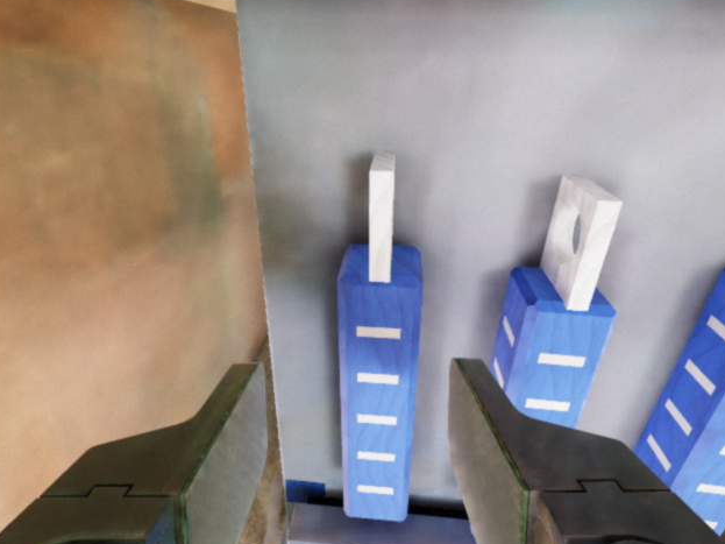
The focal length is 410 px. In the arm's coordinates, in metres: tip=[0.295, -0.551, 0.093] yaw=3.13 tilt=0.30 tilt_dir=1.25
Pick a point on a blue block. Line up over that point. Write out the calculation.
Blue block: pixel (381, 437)
Spot straight below the gripper: (365, 335)
Gap right in the picture ≈ 0.005 m
Gap up in the picture ≈ -0.035 m
Picture right, in the arm's axes = (cos(yaw), sin(yaw)) = (cos(3.13), sin(3.13)) = (-1.000, 0.012)
Picture up, in the arm's axes = (-sin(yaw), cos(yaw)) = (-0.012, -1.000)
Move = gap right * picture right + gap up * picture up = 0.005 * (-1.000, 0.012) + (-0.035) * (-0.012, -1.000) = (-0.005, 0.035) m
Target = tip + move = (0.295, -0.551) + (-0.005, 0.035) = (0.290, -0.516) m
Distance to move = sqrt((-0.005)^2 + 0.035^2) = 0.035 m
Lined up to begin with (within 0.02 m)? 0.035 >= 0.02, so no
